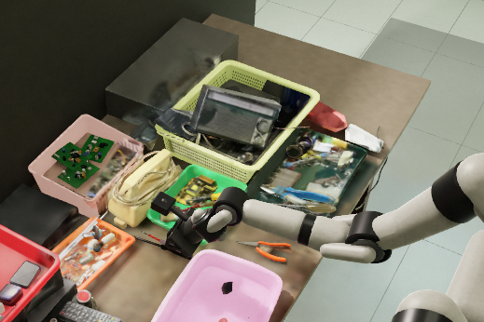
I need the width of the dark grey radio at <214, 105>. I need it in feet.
0.4
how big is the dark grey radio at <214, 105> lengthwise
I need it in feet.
0.7
